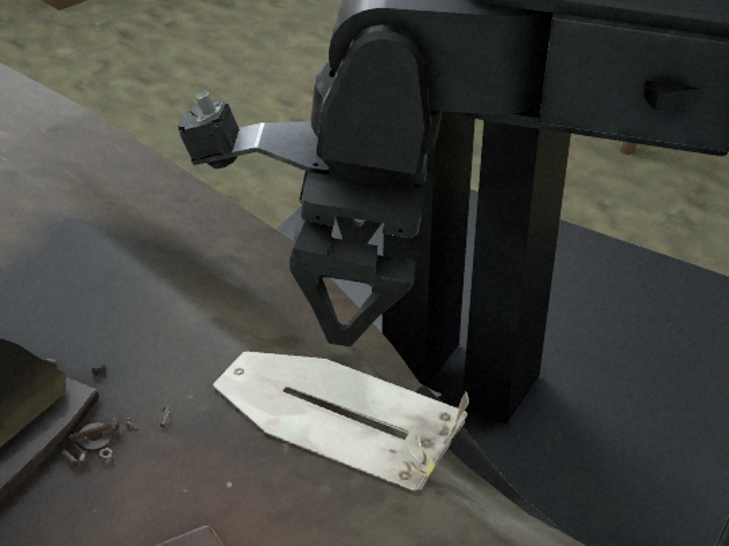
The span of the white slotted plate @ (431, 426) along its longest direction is 6.6 inches.
